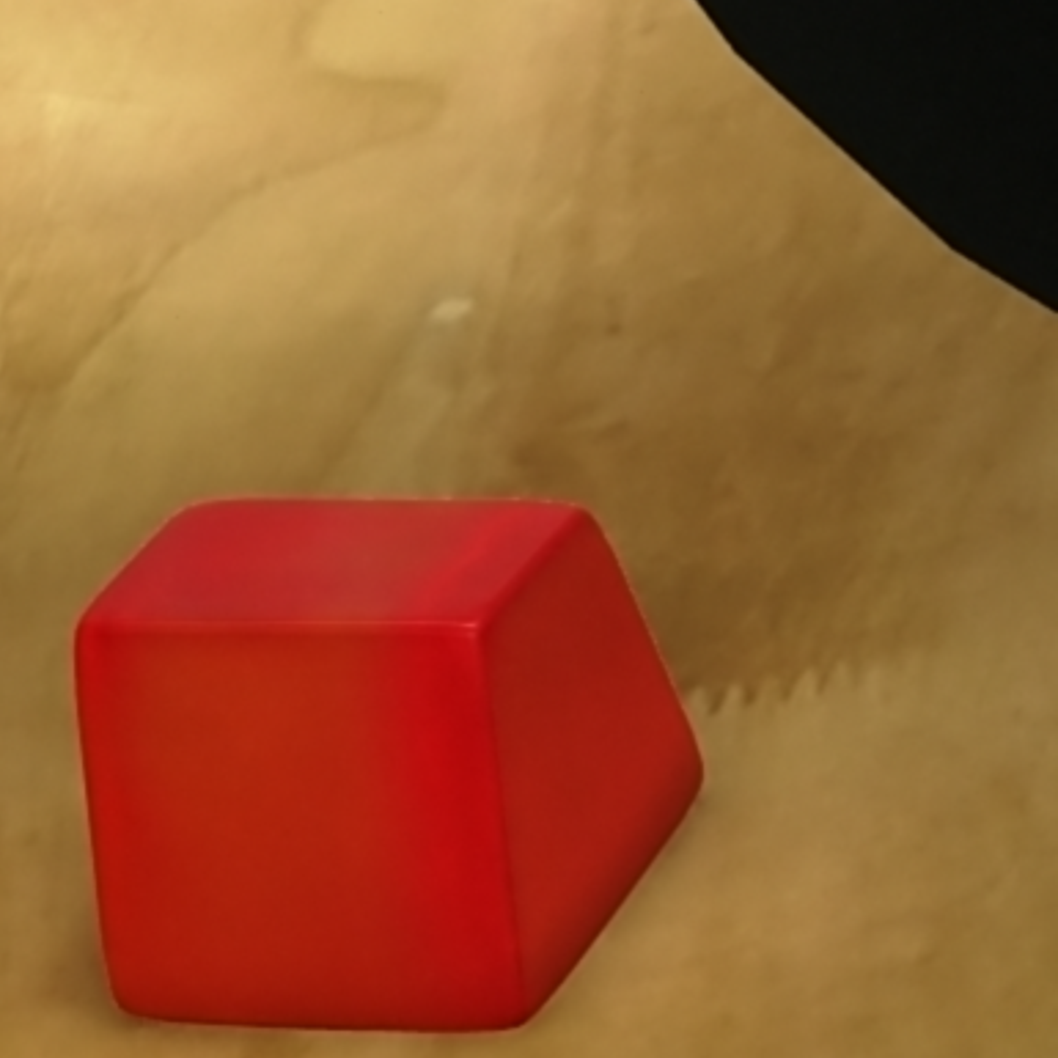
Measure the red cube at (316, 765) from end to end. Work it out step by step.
Actual size ≈ 5.4 cm
Edges: (83, 765), (703, 765)
Apparent size = 703 - 83 = 620 px
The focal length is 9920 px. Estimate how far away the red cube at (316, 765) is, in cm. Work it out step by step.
Distance = focal length · actual size / apparent size = 9920 · 5.4 / 620 = 86.4 cm
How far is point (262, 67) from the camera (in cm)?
101.7
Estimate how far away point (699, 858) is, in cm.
84.2
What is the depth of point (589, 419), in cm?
92.3
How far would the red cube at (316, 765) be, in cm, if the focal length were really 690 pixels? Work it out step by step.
Distance = focal length · actual size / apparent size = 690 · 5.4 / 620 = 6.0 cm
